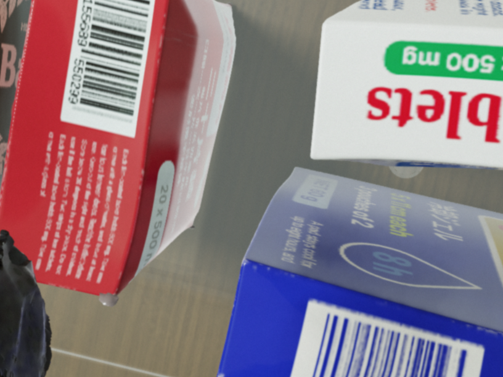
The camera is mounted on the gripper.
### Compute the distance between the fingertips and the white box at pixel (x=377, y=76). Use centimeters. No need to be exact. Answer in JSON.
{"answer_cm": 5}

### If I wanted my jaws lined up with the blue box at pixel (x=487, y=366), how far would I slide sideways (centimeters)? No need to be exact. Answer in JSON. Use signs: + is right.
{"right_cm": 3}

### In the left-right direction, how far is the surface at (x=118, y=164) from the fingers (centimeters)? No need to be exact. Answer in JSON. Use signs: + is right.
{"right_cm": -4}

